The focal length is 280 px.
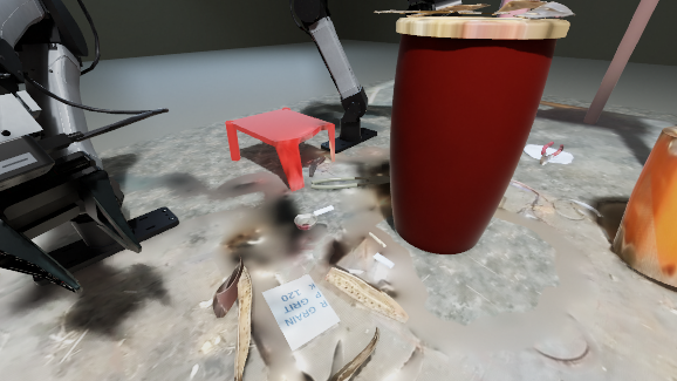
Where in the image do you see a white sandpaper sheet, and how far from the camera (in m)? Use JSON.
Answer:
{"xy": [296, 325], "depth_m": 0.371}

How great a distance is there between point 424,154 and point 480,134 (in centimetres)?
7.2

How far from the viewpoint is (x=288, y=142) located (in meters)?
0.629

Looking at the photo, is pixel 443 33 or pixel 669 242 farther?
pixel 669 242

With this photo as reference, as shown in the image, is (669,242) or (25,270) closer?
(25,270)

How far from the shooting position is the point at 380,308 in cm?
38.1

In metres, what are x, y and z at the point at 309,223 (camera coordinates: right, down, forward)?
(-0.049, 0.063, 0.545)

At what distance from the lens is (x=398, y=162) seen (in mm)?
419

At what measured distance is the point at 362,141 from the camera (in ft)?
2.877

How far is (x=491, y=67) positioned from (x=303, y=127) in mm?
468

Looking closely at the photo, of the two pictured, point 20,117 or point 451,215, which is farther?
point 451,215

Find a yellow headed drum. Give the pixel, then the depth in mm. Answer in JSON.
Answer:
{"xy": [442, 168], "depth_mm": 365}

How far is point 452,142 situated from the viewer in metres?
0.342

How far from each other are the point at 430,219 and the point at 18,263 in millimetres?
448

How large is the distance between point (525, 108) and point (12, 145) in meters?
0.462

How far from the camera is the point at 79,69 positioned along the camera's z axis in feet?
1.651

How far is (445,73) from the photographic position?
31.2 centimetres

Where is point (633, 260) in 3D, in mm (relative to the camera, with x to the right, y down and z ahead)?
(472, 111, 411)

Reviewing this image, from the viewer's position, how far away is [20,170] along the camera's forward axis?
209 millimetres
